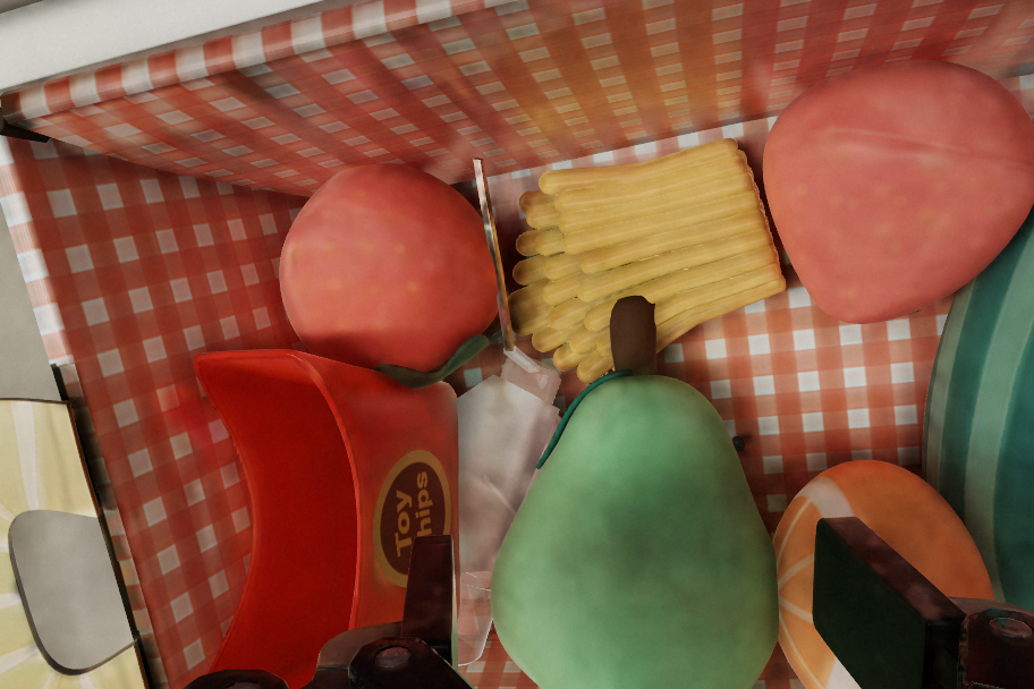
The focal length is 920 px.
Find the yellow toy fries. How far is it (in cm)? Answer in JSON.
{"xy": [670, 227], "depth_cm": 21.1}
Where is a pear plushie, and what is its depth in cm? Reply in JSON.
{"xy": [620, 619], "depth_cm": 18.8}
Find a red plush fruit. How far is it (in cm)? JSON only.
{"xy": [398, 271], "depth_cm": 19.7}
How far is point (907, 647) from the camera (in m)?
0.13
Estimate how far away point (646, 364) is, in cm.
21.5
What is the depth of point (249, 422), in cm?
20.7
